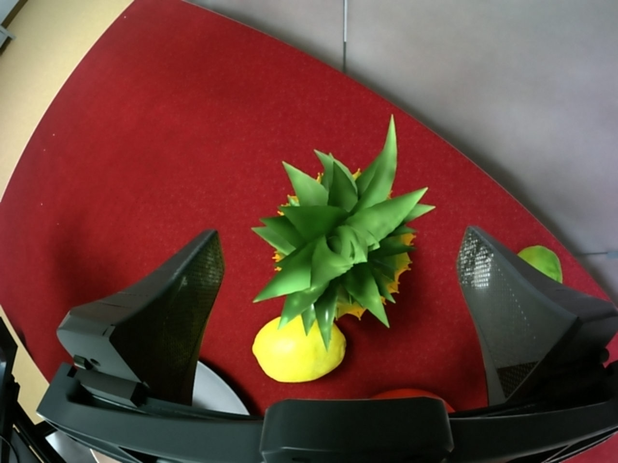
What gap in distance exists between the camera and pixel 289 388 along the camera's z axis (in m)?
0.290

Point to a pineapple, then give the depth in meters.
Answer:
(330,223), 0.130 meters

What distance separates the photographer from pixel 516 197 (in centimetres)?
33.1

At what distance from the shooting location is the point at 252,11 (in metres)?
0.327

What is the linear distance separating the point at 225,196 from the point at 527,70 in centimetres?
30.1

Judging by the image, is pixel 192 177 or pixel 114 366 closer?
pixel 114 366

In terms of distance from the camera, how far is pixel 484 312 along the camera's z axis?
0.314 feet

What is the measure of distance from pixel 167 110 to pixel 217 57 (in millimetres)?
89

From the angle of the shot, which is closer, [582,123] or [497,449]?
[497,449]

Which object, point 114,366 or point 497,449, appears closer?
point 497,449

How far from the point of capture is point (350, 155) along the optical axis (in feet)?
1.002

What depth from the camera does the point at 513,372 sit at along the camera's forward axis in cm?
7.1

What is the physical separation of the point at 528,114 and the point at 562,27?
0.099m

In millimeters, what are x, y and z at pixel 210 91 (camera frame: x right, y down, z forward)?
(-116, -165, 327)

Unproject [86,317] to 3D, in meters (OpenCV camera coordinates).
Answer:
(-0.055, 0.021, 0.060)

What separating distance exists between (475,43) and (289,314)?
0.234 meters

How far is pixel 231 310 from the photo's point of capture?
0.302 meters

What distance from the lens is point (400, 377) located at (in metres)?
0.281
